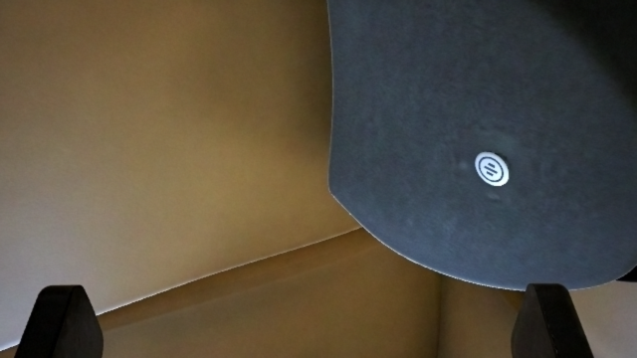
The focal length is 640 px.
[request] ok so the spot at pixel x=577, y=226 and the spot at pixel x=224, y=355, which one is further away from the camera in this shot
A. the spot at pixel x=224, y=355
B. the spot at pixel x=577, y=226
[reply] A
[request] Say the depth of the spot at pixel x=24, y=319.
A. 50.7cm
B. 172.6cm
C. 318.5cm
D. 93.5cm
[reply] A
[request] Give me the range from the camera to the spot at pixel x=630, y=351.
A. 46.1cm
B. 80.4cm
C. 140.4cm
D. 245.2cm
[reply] A
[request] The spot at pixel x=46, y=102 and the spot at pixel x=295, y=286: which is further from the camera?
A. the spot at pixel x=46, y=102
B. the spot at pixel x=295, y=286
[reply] B
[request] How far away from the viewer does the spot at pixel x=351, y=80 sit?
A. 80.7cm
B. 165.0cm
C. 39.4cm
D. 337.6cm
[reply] C
